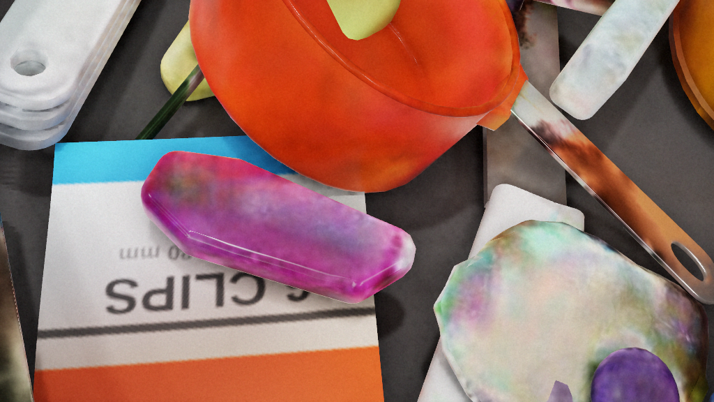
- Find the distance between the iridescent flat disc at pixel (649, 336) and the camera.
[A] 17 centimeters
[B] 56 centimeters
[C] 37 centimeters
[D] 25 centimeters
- D
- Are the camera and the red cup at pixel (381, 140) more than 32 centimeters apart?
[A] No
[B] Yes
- A
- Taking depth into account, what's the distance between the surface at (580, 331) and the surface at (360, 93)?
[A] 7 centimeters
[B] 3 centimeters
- A
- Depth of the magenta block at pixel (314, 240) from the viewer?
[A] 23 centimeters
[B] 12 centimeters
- A
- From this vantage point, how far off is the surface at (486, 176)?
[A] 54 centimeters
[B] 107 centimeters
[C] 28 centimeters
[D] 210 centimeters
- C
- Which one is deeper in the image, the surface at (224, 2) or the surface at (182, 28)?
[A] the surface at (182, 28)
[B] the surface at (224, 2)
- A
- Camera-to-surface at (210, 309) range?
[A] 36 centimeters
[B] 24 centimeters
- B
